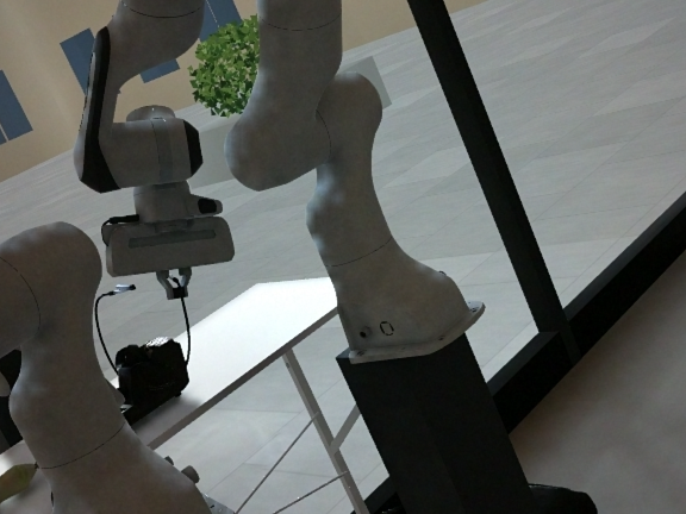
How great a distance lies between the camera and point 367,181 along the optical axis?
1450mm

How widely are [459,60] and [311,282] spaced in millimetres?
990

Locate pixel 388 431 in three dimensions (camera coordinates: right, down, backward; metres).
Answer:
(0.070, 0.266, -1.543)

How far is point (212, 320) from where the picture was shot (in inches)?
80.10

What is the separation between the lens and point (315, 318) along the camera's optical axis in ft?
5.800

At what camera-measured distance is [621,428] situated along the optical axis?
8.204 feet

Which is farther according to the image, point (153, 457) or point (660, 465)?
point (660, 465)

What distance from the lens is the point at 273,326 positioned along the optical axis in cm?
182.5

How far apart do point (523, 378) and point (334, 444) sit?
2.531 feet

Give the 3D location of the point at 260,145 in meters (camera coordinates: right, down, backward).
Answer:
(-0.111, -0.149, -1.361)

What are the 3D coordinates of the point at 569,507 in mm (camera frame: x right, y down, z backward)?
(480, 531, -2131)

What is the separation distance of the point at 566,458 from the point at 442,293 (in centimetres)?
121.0

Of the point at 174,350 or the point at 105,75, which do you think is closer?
the point at 105,75

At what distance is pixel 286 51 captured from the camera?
1304 mm

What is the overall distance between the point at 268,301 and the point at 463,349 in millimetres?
572

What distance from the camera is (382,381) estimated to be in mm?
1492

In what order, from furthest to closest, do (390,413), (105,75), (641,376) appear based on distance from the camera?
1. (641,376)
2. (390,413)
3. (105,75)

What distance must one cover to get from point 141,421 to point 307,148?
55.6 cm

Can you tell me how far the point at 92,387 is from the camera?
116.0 centimetres

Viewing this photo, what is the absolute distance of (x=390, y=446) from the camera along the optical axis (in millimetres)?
1560

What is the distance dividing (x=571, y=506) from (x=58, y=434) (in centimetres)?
131.9

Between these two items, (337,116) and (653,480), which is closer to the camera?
(337,116)

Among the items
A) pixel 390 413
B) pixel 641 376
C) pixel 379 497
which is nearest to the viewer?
pixel 390 413
